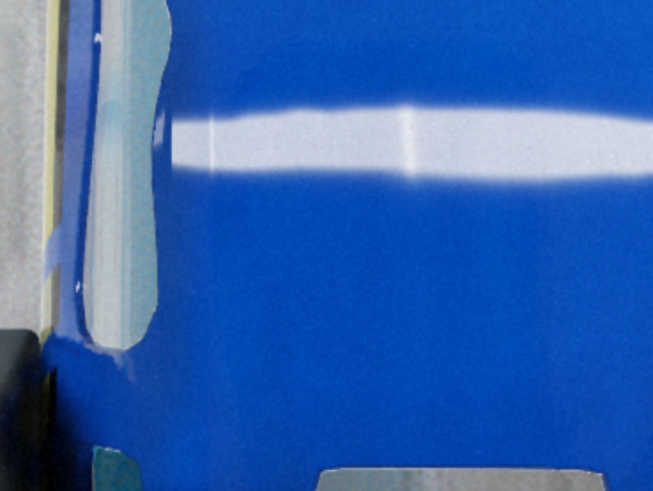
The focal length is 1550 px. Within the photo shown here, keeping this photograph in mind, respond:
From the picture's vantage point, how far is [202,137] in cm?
8.3

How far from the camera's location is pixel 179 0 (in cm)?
8.3

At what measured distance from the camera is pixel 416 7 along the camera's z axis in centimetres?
8.3

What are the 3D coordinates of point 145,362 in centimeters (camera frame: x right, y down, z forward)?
(-1.0, 0.6, 8.5)

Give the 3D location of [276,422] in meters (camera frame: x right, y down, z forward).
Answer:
(-0.003, 0.010, 0.084)

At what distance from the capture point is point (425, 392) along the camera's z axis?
0.083 meters

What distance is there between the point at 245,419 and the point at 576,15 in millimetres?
28

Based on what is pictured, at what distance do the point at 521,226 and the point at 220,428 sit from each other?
0.064 ft

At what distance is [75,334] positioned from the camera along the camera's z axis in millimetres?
97

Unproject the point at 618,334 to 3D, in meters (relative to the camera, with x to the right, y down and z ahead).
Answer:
(0.016, 0.005, 0.084)

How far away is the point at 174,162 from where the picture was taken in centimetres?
8.3

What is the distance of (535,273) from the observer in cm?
8.4

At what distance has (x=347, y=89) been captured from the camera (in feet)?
0.271

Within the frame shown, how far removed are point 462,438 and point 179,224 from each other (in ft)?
0.063

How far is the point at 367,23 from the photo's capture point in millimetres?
83
